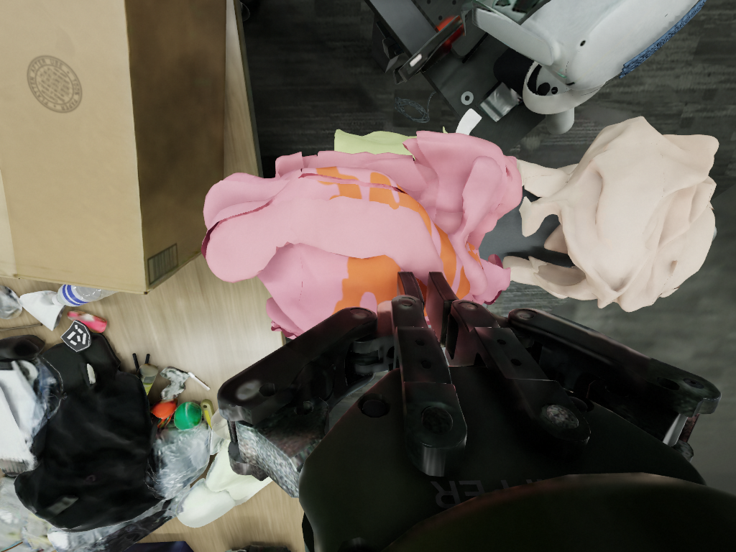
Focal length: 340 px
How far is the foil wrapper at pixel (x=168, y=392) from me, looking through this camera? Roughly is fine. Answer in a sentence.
The foil wrapper at pixel (x=168, y=392) is at a depth of 81 centimetres.
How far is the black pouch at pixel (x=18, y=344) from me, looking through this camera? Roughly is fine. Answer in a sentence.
The black pouch at pixel (x=18, y=344) is at a depth of 73 centimetres.
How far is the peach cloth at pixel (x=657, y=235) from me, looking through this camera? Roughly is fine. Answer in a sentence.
The peach cloth at pixel (x=657, y=235) is at a depth of 27 centimetres.
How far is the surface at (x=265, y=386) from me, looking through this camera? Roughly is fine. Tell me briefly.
The surface at (x=265, y=386) is at a depth of 9 centimetres.
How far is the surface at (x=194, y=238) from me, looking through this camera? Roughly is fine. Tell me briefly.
The surface at (x=194, y=238) is at a depth of 55 centimetres.
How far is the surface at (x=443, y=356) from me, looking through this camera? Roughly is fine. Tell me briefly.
The surface at (x=443, y=356) is at a depth of 9 centimetres.
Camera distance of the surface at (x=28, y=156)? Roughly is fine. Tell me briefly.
The depth at the surface at (x=28, y=156) is 38 centimetres.
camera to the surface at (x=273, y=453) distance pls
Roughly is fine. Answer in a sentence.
Along the camera's viewing axis, the surface at (x=273, y=453) is 8 centimetres out.
